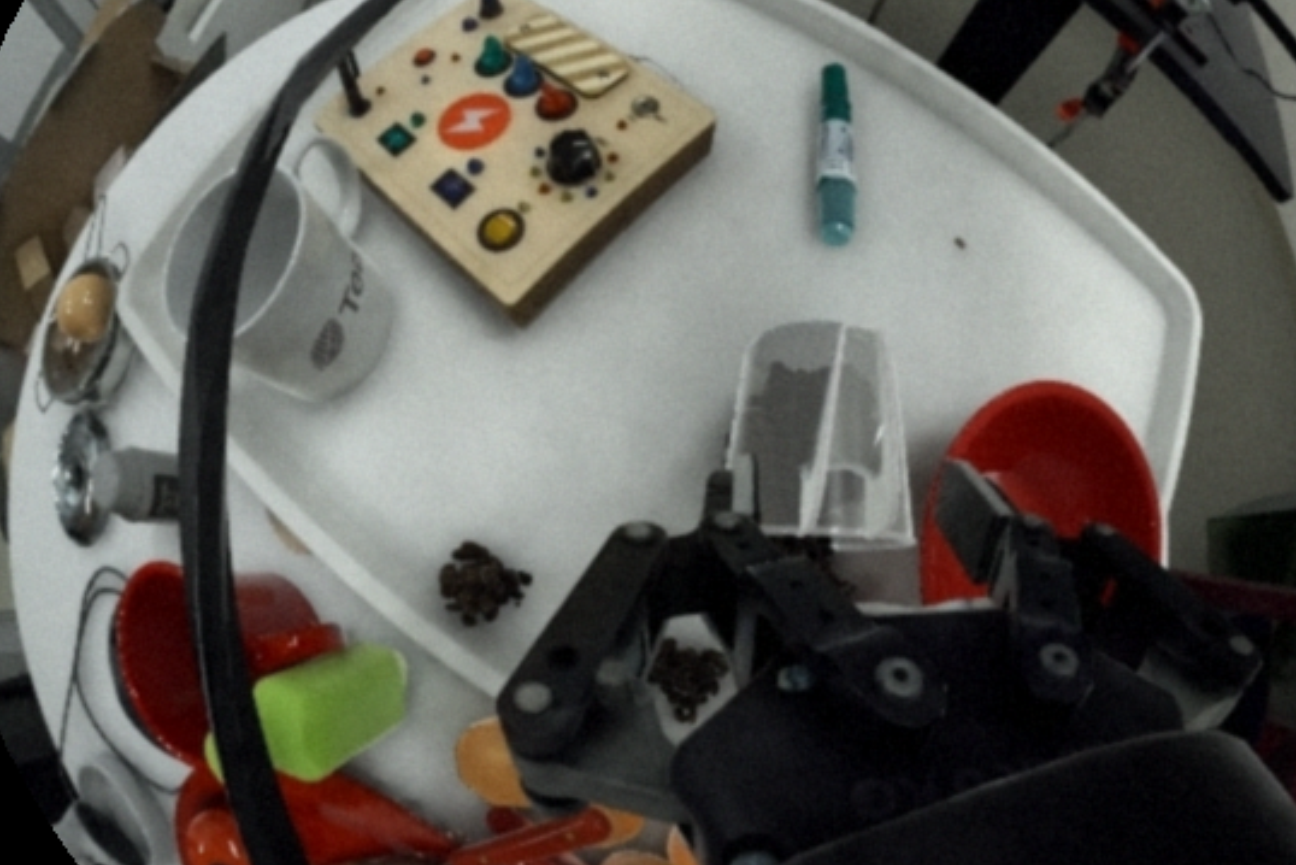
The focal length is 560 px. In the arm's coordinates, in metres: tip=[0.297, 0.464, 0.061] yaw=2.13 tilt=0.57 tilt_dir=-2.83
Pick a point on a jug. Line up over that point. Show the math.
Jug: at (851, 451)
Where the gripper would land: (821, 483)
Gap right in the image ≈ 0.003 m
Gap up in the image ≈ 0.009 m
Image right, in the arm's axes = (cos(yaw), sin(yaw)) = (cos(2.13), sin(2.13)) = (-0.531, 0.848)
Image up, in the arm's axes = (-sin(yaw), cos(yaw)) = (-0.848, -0.531)
Move = gap right × image right + gap up × image up = 0.003 × (-0.531, 0.848) + 0.009 × (-0.848, -0.531) = (-0.009, -0.002) m
New position = tip + move = (0.297, 0.464) + (-0.009, -0.002) = (0.288, 0.462) m
Distance to move = √((-0.009)² + (-0.002)²) = 0.009 m
Lined up already (within 0.02 m)? 0.009 < 0.02, so yes
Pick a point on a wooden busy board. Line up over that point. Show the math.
Wooden busy board: at (497, 198)
Where the gripper would land: (821, 483)
Gap right in the image ≈ -0.144 m
Gap up in the image ≈ 0.126 m
Image right, in the arm's axes = (cos(yaw), sin(yaw)) = (cos(2.13), sin(2.13)) = (-0.531, 0.848)
Image up, in the arm's axes = (-sin(yaw), cos(yaw)) = (-0.848, -0.531)
Move = gap right × image right + gap up × image up = -0.144 × (-0.531, 0.848) + 0.126 × (-0.848, -0.531) = (-0.030, -0.189) m
New position = tip + move = (0.297, 0.464) + (-0.030, -0.189) = (0.267, 0.275) m
Distance to move = √((-0.030)² + (-0.189)²) = 0.191 m
Lined up already (within 0.02 m)? 0.191 ≥ 0.02, so no
